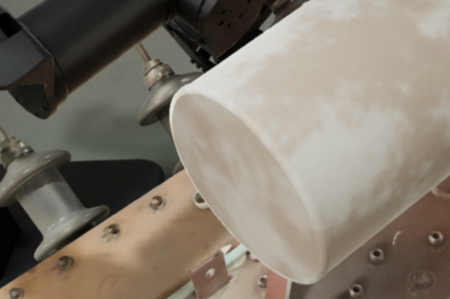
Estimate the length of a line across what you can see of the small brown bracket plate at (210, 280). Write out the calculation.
Real size ≈ 4.6 cm
Edge pixels: (194, 287), (225, 265)
Size in pixels = √((225 - 194)² + (287 - 265)²) = 38 px
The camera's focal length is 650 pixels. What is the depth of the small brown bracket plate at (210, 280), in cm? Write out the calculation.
Distance from the camera = focal length × real size / size in pixels = 650 × 4.6 / 38 = 78.7 cm
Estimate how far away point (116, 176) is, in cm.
147.1
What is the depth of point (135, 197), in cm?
141.7
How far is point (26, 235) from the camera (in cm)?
141.3
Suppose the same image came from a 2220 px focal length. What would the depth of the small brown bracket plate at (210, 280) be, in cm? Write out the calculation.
Distance from the camera = focal length × real size / size in pixels = 2220 × 4.6 / 38 = 268.7 cm
